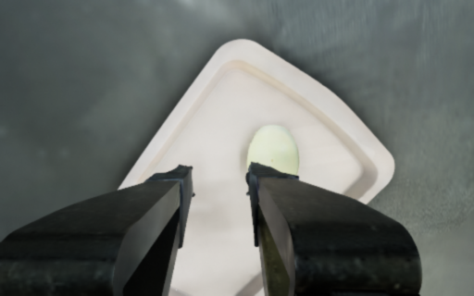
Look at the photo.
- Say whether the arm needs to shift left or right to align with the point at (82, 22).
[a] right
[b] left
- [b] left
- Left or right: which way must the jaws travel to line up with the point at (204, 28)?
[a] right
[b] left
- [b] left
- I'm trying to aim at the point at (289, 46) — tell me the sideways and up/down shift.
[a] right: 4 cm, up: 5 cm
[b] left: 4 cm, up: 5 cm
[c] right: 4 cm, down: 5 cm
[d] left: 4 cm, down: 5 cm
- [a] right: 4 cm, up: 5 cm
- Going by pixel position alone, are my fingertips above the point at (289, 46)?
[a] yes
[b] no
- [b] no
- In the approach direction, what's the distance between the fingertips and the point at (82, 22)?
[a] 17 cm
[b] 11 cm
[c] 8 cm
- [c] 8 cm
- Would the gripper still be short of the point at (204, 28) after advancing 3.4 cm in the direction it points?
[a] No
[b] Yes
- [b] Yes
